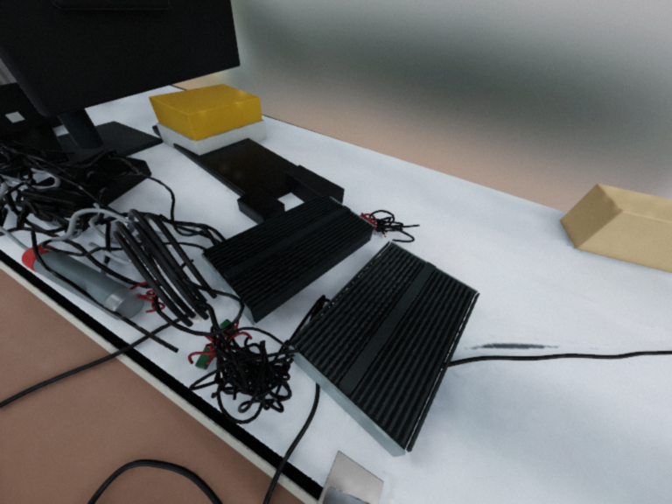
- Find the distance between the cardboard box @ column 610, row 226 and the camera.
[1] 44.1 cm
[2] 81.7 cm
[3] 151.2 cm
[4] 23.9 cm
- 1
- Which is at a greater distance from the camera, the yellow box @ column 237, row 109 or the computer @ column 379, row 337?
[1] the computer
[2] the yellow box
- 2
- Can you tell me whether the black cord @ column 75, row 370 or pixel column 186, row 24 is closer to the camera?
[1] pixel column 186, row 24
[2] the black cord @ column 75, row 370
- 2
